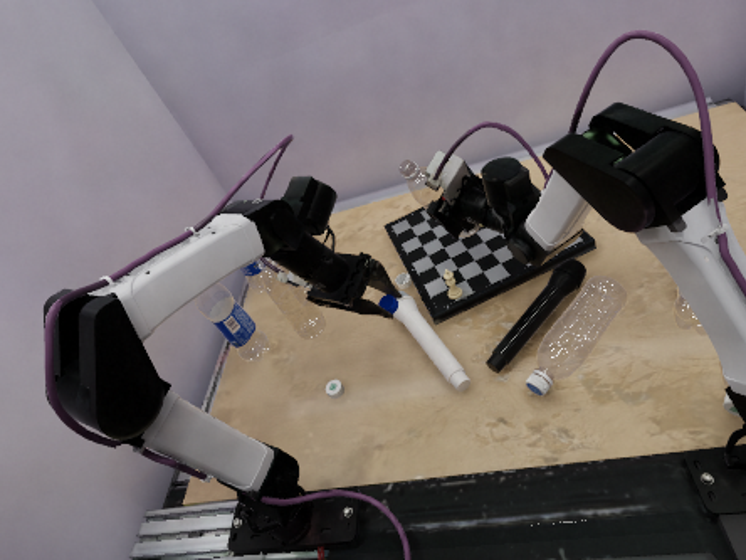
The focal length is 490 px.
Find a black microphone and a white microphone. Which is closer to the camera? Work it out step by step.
Black microphone: pixel (540, 308), depth ≈ 78.5 cm
White microphone: pixel (412, 318), depth ≈ 86.4 cm
Comparison: 78.5 < 86.4
Closer: black microphone
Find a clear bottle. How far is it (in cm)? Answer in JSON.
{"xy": [246, 332], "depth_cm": 93.5}
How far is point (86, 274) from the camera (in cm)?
82.8
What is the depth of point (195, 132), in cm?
118.9
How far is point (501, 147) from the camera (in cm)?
117.2
